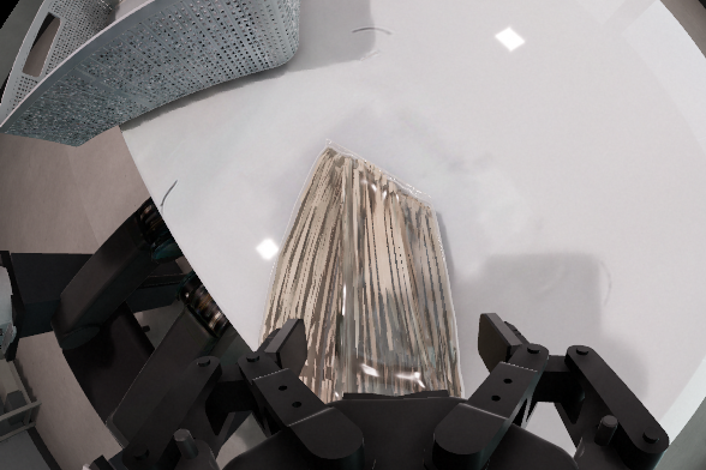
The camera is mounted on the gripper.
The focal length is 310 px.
Before grasping the grey container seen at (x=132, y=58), does the gripper need to go left? (Y/N)
=> Y.
What is the fingertip distance to point (x=462, y=283)? Measure in m.
=> 0.099 m.
what correction lines the end effector up with point (x=465, y=341)? horizontal and vertical
Measure in m.
=> 0.060 m right; 0.045 m down.
Gripper needs to go left or right to reach point (x=551, y=44)?
=> Right.
How far forward along the gripper's axis does the grey container sit relative to the gripper's fingertips? Measure in m.
=> 0.034 m.
